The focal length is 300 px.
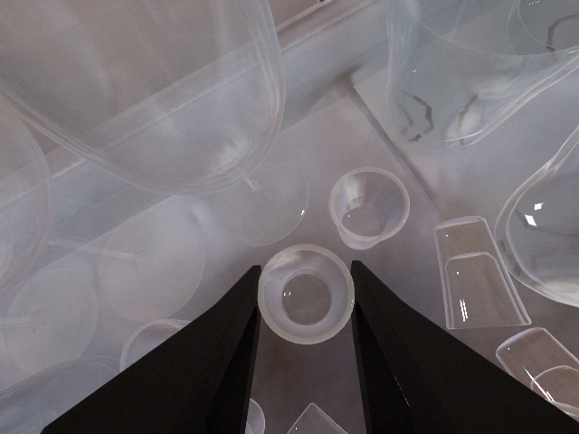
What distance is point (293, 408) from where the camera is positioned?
6.26 inches

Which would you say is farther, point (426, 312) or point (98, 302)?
point (98, 302)

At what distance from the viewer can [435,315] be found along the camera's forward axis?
16.0cm

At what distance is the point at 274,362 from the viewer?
0.545 ft

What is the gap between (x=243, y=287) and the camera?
9.2 cm

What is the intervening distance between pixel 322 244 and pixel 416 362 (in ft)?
0.416

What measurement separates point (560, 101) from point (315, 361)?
0.211 metres

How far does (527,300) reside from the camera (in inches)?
6.21

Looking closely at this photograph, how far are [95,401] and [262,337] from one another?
0.129 meters

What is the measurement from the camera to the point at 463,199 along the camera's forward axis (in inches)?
6.94

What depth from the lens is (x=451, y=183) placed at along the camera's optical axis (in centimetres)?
18.0

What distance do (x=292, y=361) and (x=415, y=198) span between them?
11.6 cm

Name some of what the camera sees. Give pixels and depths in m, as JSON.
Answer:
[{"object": "small clear glass", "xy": [301, 287], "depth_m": 0.138}, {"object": "wine glass", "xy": [61, 319], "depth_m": 0.185}]

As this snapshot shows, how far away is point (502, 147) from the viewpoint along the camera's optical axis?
0.594ft

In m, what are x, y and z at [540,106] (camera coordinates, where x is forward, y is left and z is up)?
(0.184, -0.153, 0.067)

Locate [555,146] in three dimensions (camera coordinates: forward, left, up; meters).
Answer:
(0.176, -0.155, 0.041)

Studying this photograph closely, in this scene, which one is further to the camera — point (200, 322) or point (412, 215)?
point (412, 215)

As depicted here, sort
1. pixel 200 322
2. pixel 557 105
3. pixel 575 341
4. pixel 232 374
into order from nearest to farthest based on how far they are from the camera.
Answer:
pixel 200 322
pixel 232 374
pixel 575 341
pixel 557 105
